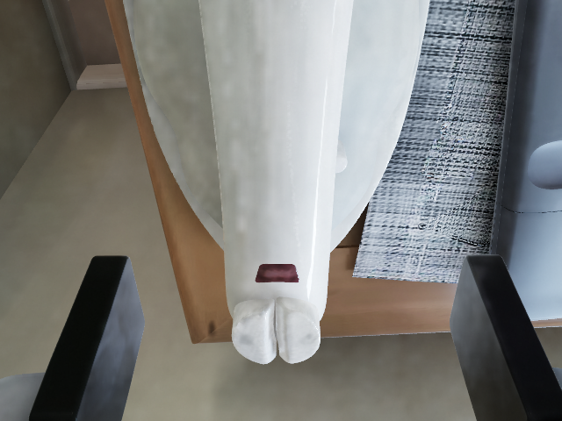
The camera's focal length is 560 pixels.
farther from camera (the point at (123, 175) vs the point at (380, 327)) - the point at (123, 175)
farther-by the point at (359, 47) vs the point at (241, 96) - 7 centimeters
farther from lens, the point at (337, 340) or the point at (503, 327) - the point at (337, 340)
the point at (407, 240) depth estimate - 31 centimeters
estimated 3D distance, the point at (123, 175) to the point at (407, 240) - 45 centimeters
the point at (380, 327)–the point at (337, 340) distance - 11 centimeters
